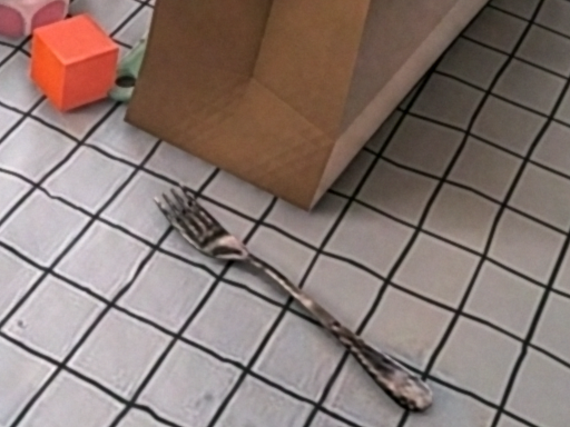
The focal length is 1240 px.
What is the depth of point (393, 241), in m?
0.683
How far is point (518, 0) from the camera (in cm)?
88.1
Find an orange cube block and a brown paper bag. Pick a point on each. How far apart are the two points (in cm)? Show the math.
Orange cube block: at (76, 78), depth ≈ 72.6 cm
Brown paper bag: at (265, 60), depth ≈ 67.4 cm
Offset in the image plane ≈ 10.6 cm
Depth offset = 72.6 − 67.4 = 5.2 cm
Distance = √(offset in the image plane² + depth offset²) = √(10.6² + 5.2²) = 11.8 cm
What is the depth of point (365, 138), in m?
0.732
